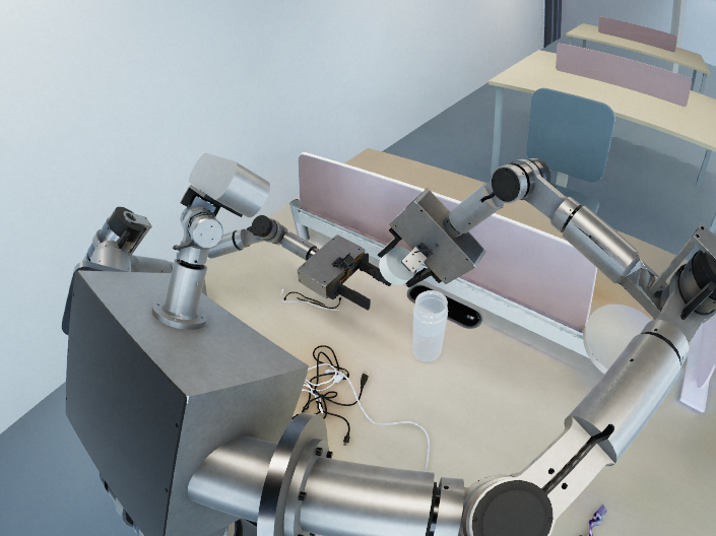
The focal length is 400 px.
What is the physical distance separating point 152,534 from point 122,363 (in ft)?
0.67

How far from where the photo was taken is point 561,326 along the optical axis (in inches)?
30.08

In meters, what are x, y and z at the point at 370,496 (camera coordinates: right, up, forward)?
(0.014, -0.204, 0.320)

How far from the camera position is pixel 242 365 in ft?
1.27

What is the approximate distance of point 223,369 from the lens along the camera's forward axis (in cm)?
36.9

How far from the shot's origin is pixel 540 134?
69.36 inches

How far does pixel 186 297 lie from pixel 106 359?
0.397 feet

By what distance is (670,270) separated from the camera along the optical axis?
0.36m

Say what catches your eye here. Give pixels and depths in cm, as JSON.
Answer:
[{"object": "clear plastic container", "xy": [426, 328], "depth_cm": 79.7}, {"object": "grey divider rail", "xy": [543, 320], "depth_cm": 78.8}]

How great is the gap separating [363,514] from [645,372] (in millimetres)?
280

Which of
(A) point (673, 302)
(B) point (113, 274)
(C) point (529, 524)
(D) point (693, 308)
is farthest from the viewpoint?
(B) point (113, 274)

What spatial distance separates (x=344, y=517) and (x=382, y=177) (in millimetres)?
707

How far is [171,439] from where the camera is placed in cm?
31.2

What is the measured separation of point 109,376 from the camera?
1.242 feet

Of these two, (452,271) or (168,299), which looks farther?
(452,271)

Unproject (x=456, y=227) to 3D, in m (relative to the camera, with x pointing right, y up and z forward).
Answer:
(0.148, 0.059, 0.588)

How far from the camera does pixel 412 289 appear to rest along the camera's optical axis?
1052mm

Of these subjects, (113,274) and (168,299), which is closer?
(168,299)
